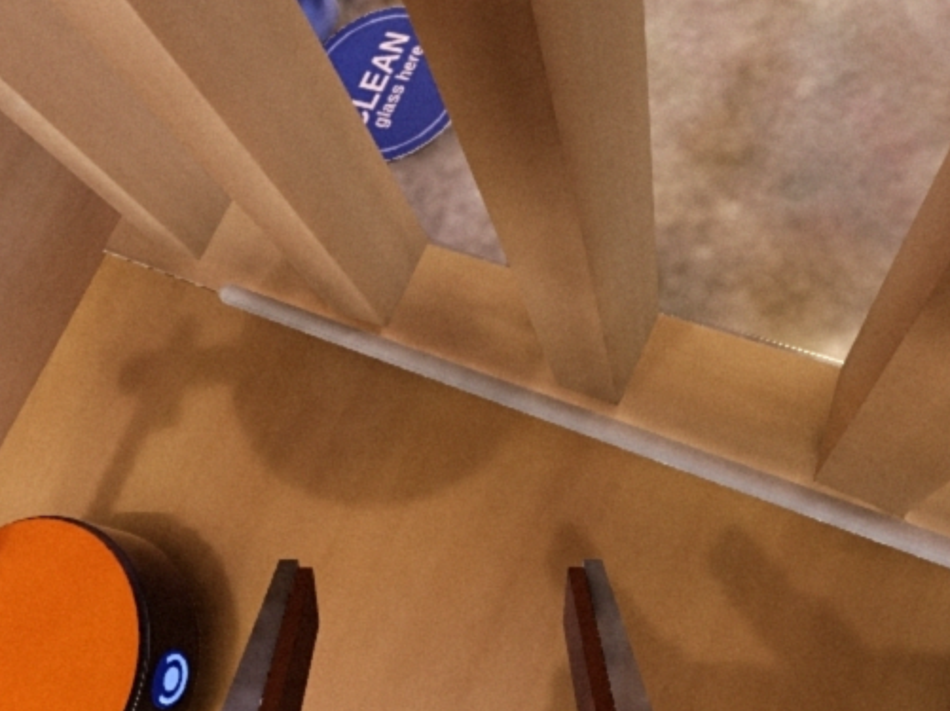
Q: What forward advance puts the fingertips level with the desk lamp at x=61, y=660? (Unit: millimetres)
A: 79 mm from the fingertips.
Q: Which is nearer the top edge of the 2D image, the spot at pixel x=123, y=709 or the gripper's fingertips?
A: The gripper's fingertips are nearer the top of the 2D image than the spot at pixel x=123, y=709.
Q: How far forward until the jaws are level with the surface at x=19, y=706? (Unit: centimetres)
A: 7.1 cm forward.
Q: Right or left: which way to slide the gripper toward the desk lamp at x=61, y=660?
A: My answer: left.
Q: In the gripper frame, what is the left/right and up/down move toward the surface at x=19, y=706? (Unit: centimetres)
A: It's 14.8 cm left and 11.2 cm down in the gripper's frame.
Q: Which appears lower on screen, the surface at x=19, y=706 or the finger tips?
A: In the 2D image, the surface at x=19, y=706 appears lower than the finger tips.
